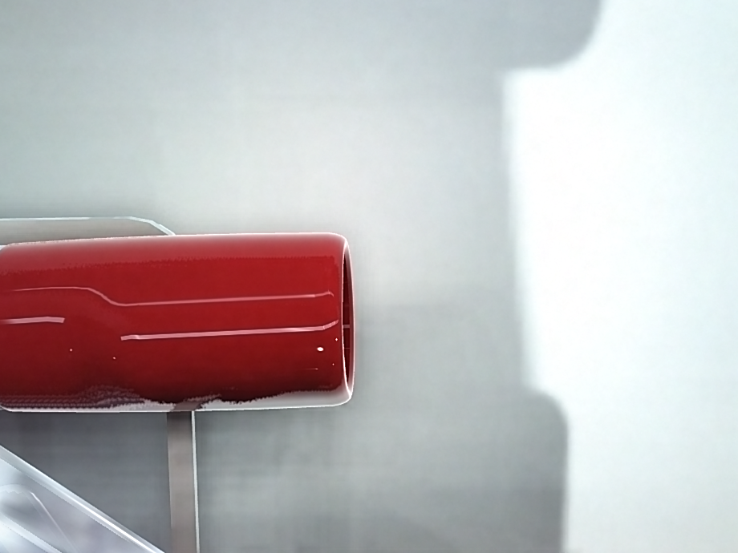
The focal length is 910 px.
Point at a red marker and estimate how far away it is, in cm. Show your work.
Location: (91, 351)
Edge pixels: (132, 236), (136, 411)
Apparent size = √((136 − 132)² + (411 − 236)²) = 175 px
Physical size ≈ 1.5 cm
Depth = focal length × physical size ÷ apparent size = 910 × 1.5 ÷ 175 = 7.8 cm
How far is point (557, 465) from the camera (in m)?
0.116
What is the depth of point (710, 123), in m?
0.109
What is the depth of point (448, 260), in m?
0.112
